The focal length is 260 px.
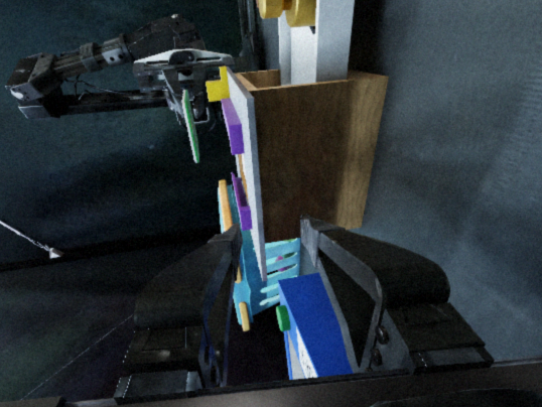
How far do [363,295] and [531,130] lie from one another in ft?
0.286

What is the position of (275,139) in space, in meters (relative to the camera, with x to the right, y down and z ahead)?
(0.003, -0.042, 0.174)

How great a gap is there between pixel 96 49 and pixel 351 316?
594 mm

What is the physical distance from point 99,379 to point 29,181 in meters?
0.580

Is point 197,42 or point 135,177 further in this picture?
point 135,177

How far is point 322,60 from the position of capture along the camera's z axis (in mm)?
162

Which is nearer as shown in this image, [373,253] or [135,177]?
[373,253]

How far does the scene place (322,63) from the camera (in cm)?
16.3

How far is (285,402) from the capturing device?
0.056 meters

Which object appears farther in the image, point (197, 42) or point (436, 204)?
point (197, 42)

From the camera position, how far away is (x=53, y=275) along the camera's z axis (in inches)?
28.86

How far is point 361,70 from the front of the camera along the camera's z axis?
19.9 centimetres

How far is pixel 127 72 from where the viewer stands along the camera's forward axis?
699mm

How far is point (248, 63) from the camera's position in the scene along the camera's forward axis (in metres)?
0.535

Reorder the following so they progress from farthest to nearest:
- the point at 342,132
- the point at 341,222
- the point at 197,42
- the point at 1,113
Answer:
the point at 1,113, the point at 197,42, the point at 341,222, the point at 342,132

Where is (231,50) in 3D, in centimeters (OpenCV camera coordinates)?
(-11.4, -42.7, 73.2)

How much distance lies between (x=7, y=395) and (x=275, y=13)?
700 mm

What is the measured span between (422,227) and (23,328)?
0.813 m

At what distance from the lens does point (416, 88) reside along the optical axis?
14.9 centimetres

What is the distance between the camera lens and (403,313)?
0.240ft

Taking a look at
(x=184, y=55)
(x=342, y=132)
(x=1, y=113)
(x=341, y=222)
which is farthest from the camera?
(x=1, y=113)

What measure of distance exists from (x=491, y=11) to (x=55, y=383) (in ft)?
2.305

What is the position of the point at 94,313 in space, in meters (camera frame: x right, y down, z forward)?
(-0.419, 0.262, 0.586)
